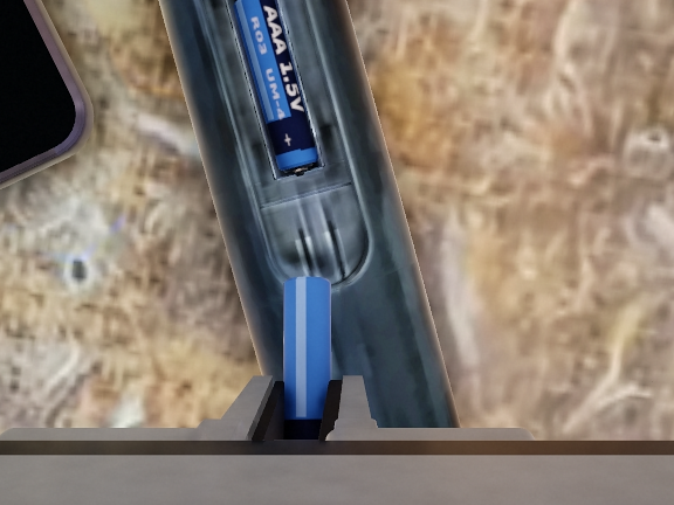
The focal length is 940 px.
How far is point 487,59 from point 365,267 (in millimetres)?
68

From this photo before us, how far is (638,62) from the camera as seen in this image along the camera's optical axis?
0.808 ft

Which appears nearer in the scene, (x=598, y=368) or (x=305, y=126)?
(x=305, y=126)

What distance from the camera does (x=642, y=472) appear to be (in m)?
0.094

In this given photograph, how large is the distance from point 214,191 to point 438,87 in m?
0.065

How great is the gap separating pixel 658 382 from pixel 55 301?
16.3 cm

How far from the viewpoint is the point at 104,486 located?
0.301 feet

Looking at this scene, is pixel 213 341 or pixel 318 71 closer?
pixel 318 71

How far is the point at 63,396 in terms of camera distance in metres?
0.249

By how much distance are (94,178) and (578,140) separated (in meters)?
0.128

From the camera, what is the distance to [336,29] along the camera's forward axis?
22.1 centimetres

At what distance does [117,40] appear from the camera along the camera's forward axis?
0.242 m

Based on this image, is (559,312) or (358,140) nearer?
(358,140)

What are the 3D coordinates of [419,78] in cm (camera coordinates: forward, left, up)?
(24.5, -2.2, 4.6)

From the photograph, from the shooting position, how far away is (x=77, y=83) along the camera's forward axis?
0.761 ft

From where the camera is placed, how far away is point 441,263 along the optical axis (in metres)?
0.249

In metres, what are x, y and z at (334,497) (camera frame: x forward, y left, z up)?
(0.088, 0.000, -0.023)
